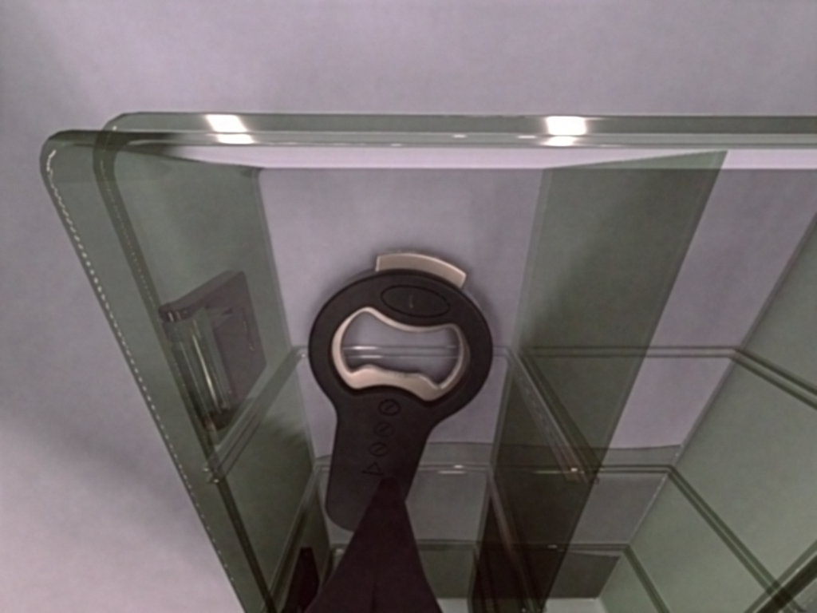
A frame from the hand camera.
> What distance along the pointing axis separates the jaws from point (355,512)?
0.3 inches
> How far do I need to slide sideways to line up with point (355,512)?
0.5 inches to the left
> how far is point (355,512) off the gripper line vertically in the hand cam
0.7 inches down
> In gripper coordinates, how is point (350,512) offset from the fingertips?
0.5 inches to the left; 0.7 inches down; 0.3 inches forward
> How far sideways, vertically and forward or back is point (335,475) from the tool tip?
0.7 inches to the left; 0.0 inches up; 0.2 inches forward
